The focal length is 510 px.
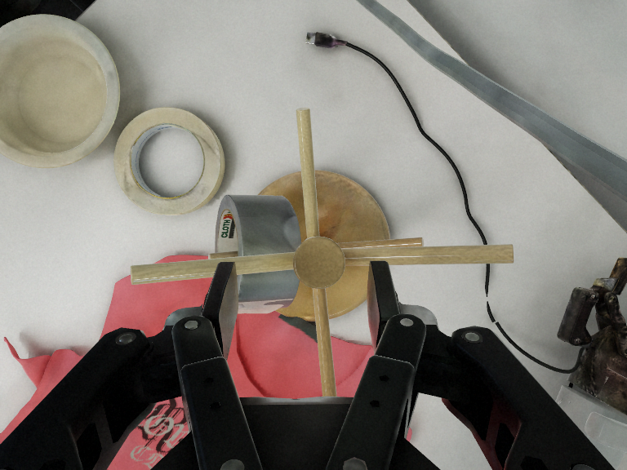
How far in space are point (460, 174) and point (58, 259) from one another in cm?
45.8

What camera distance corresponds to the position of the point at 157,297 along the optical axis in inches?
22.05

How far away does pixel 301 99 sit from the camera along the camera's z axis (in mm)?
567

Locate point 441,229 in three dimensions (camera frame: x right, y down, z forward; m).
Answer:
(0.142, -0.006, 0.569)

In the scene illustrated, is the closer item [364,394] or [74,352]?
[364,394]

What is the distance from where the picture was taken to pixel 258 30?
0.57 m

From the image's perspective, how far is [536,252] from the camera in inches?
22.38

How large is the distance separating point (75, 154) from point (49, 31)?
0.439 feet

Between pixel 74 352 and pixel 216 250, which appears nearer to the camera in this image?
pixel 216 250

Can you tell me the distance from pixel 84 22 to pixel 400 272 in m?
0.45

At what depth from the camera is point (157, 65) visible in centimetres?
56.8

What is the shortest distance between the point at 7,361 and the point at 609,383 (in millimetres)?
643

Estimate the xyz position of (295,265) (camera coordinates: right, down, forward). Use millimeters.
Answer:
(-8, 13, 221)

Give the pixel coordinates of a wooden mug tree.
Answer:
(335,269)

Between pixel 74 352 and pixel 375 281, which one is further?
pixel 74 352

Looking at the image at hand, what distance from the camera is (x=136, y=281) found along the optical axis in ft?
0.75

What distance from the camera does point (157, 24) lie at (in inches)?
22.33

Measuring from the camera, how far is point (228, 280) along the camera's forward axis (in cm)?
18.1

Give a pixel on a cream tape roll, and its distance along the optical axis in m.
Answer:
(150, 203), 0.548 m
